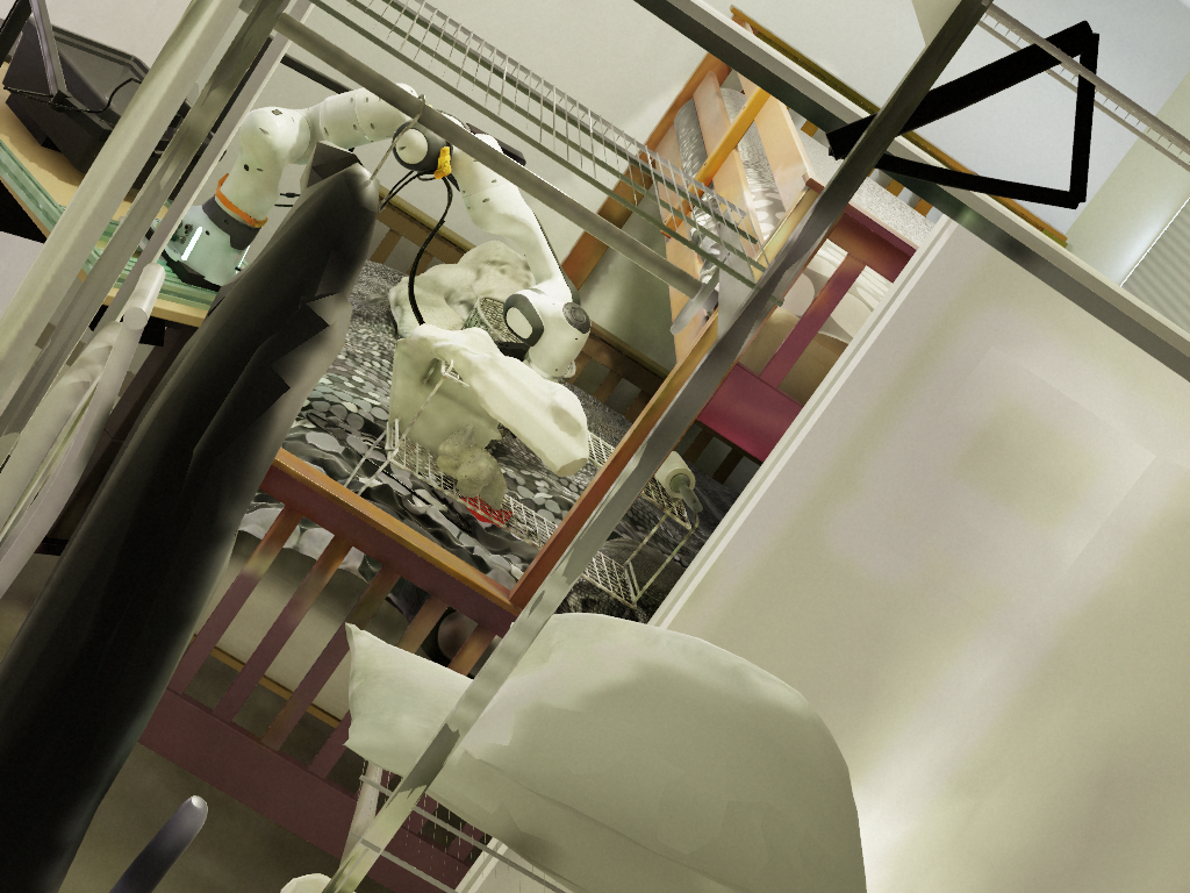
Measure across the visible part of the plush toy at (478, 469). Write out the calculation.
True size ≈ 8.7 cm
Edges: (455, 485), (494, 459)
Apparent size = √((494 - 455)² + (485 - 459)²) = 47 px
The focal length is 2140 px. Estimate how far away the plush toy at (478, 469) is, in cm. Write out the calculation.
Distance from the camera = focal length · true size / apparent size = 2140 · 8.7 / 47 = 396.1 cm
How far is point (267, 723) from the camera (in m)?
4.869
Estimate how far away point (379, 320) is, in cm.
518.1
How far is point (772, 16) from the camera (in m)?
5.585
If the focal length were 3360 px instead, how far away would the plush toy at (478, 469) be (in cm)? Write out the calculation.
Distance from the camera = focal length · true size / apparent size = 3360 · 8.7 / 47 = 622.0 cm
